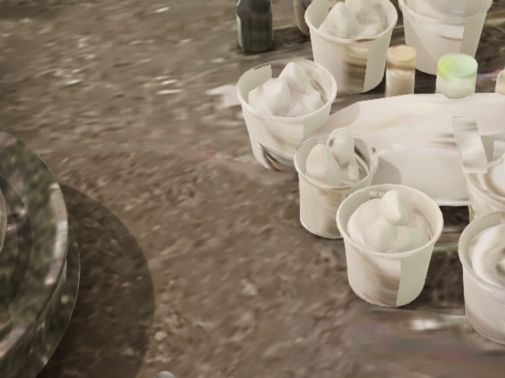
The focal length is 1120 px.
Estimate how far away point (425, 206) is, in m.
0.591
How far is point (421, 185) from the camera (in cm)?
62.2
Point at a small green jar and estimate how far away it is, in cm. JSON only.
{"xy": [465, 66], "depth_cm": 67.6}
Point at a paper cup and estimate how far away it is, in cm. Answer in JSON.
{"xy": [327, 177], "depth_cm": 59.9}
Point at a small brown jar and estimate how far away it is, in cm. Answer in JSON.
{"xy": [398, 73], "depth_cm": 69.7}
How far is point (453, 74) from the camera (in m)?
0.672
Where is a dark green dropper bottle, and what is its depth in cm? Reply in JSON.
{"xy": [252, 29], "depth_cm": 76.1}
